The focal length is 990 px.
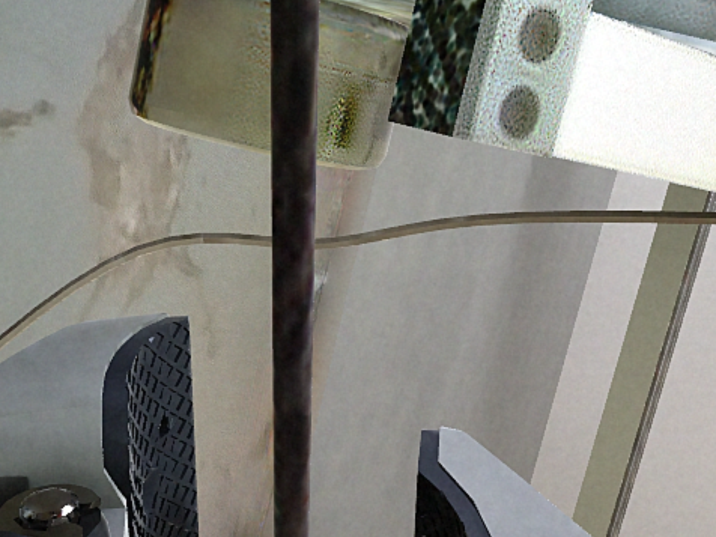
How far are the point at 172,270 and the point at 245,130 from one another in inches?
64.31

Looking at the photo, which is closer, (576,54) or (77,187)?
(576,54)

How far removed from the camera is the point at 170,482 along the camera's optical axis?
0.374 ft

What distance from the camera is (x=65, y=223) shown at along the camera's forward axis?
1.617 metres

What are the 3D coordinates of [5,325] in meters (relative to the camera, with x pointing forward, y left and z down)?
(1.554, 0.561, 0.091)

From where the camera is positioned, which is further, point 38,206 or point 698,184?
point 38,206

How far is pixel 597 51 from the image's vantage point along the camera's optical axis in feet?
0.680

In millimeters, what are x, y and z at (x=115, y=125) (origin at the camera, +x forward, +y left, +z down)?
(1663, 411, -242)

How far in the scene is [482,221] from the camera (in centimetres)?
39.8

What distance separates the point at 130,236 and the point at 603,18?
164.8 centimetres

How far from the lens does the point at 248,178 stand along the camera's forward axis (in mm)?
2108

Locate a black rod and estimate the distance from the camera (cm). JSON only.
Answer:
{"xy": [286, 12], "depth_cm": 11.2}

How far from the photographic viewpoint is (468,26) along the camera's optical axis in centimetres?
19.0

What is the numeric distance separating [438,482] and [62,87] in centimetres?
151.4

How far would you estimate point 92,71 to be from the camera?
1.576m

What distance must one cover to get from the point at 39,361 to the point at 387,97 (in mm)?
280

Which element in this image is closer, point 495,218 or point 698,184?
point 698,184

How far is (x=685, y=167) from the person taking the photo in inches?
9.20
